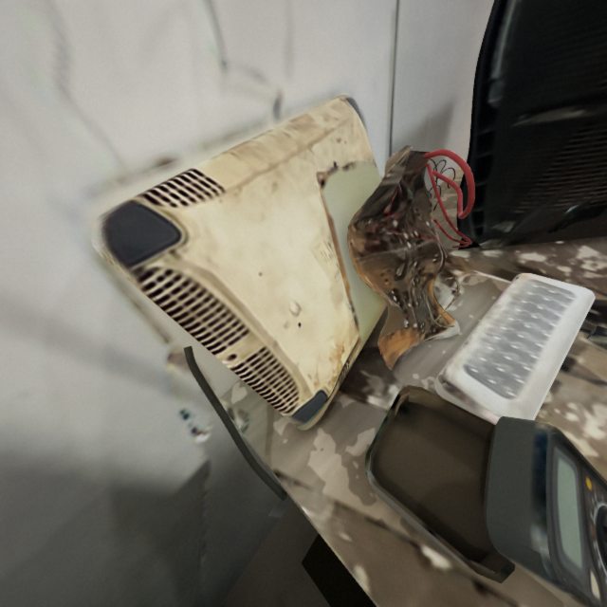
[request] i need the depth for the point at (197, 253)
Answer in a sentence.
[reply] Looking through the camera, the point at (197, 253) is about 17.2 cm away.
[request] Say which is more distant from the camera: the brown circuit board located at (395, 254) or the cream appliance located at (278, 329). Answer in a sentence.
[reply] Of the two, the brown circuit board located at (395, 254) and the cream appliance located at (278, 329), the farther is the brown circuit board.
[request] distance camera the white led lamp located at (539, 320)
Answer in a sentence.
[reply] From the lens, the white led lamp located at (539, 320) is about 27.4 cm away.
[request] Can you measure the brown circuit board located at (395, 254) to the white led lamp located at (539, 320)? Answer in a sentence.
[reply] A string stretched from the brown circuit board located at (395, 254) to the white led lamp located at (539, 320) would measure 20.0 cm.
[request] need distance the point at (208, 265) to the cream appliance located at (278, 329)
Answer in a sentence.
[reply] The distance from the point at (208, 265) to the cream appliance located at (278, 329) is 8.7 cm.
